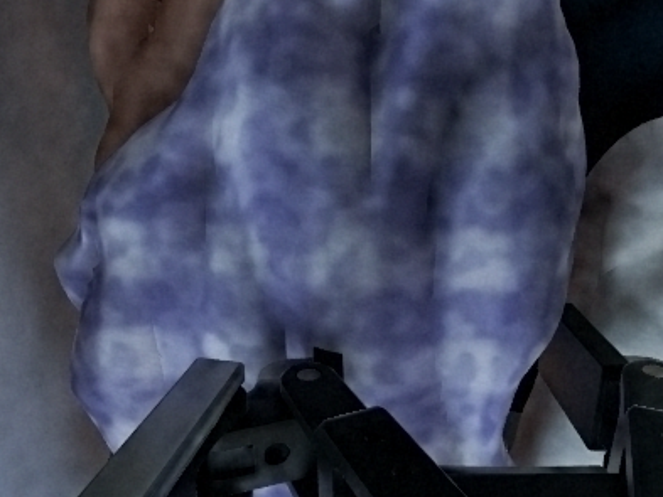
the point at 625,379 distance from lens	117 mm.
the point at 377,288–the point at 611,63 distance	108 mm.
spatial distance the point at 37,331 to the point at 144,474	93 mm.
